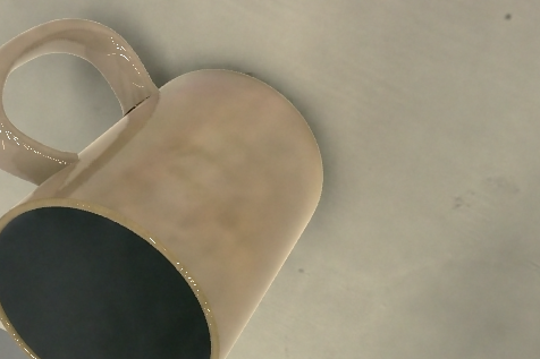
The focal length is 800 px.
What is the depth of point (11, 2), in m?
0.351
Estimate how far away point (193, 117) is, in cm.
28.9
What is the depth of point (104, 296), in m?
0.319
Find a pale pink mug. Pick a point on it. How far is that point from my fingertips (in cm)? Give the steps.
Where the fingertips would meet: pixel (307, 353), depth ~ 13.5 cm
Pale pink mug: pixel (167, 301), depth ~ 33.1 cm
Forward = object depth - fingertip depth = 33.1 - 13.5 = 19.6 cm
Right of the fingertips ~ -5.6 cm
Down from the fingertips ~ 0.8 cm
Distance = sqrt(forward**2 + right**2 + down**2) = sqrt(19.6**2 + (-5.6)**2 + 0.8**2) = 20.4 cm
